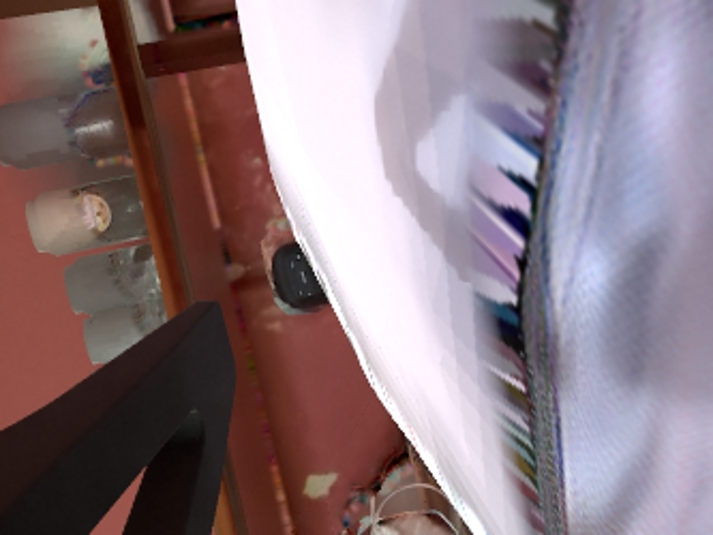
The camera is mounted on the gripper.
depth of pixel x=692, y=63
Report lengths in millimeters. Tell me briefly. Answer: Pixel x=692, y=63 is at a depth of 83 millimeters.
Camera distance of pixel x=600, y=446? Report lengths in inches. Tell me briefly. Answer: Seen from the camera, pixel x=600, y=446 lies at a depth of 4.5 inches.
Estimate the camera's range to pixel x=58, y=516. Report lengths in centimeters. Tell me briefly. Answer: Measured from the camera, pixel x=58, y=516 is 8.1 centimeters away.
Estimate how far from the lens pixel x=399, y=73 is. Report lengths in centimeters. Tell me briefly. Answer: Pixel x=399, y=73 is at a depth of 12.0 centimeters.
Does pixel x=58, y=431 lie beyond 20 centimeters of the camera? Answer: nope
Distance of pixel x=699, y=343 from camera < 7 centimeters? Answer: nope
